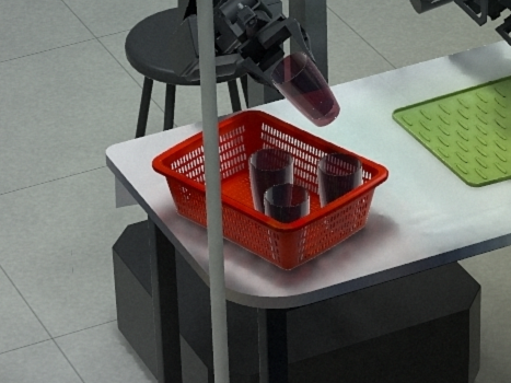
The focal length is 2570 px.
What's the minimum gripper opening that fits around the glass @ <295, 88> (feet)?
around 0.2 feet
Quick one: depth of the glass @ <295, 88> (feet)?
around 14.3 feet
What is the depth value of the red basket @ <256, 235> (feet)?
around 14.3 feet
